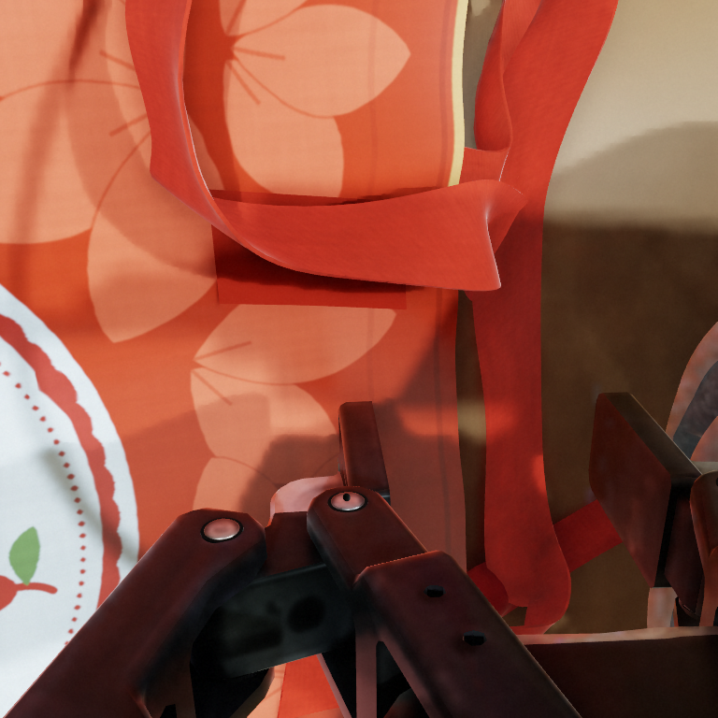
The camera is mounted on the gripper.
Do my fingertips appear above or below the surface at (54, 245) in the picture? below
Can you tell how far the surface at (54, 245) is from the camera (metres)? 0.159 m
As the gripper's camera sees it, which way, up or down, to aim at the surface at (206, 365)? up
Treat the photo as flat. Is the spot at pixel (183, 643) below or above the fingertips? below
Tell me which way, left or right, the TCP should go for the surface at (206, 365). left
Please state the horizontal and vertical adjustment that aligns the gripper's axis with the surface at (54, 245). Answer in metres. left by 0.083 m, up by 0.040 m
